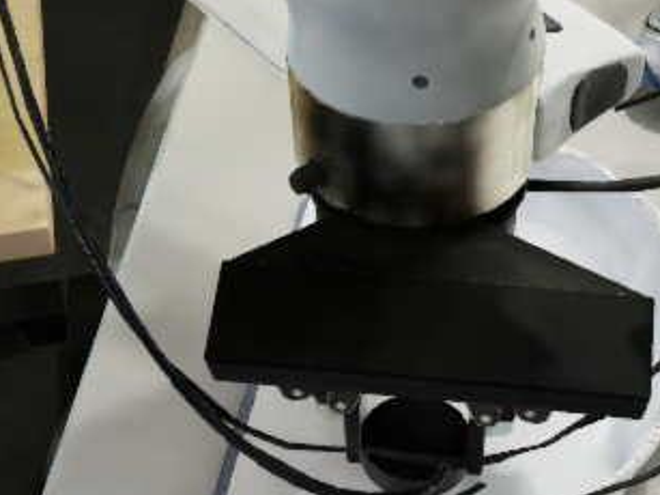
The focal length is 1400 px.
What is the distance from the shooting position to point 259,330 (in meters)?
0.450

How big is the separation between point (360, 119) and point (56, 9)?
2.081 m

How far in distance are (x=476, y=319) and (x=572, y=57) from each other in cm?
10.7

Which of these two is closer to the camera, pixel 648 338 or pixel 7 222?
pixel 648 338

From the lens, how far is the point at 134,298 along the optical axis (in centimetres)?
72.0

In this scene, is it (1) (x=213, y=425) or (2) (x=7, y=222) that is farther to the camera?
(2) (x=7, y=222)

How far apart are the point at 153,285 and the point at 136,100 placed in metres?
1.547

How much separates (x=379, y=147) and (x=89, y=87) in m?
1.875

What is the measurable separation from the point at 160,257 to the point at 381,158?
0.307 metres

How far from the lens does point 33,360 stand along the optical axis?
72.79 inches

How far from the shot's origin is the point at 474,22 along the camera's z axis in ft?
1.381

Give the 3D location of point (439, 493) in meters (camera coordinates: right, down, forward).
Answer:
(0.048, 0.107, 0.611)

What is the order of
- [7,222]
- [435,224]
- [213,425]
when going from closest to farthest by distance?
[435,224] → [213,425] → [7,222]

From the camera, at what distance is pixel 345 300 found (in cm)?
45.2

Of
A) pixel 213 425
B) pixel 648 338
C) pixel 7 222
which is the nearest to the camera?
pixel 648 338

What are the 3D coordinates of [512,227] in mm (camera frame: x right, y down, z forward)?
(68, -8, 521)

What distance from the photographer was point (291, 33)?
464 millimetres

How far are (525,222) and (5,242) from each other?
416 mm

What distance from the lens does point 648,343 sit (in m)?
0.437

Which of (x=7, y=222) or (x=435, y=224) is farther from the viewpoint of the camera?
(x=7, y=222)

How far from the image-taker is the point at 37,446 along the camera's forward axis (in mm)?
1746

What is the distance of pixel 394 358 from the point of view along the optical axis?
0.442m

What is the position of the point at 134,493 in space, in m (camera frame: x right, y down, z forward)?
(-0.088, 0.110, 0.631)
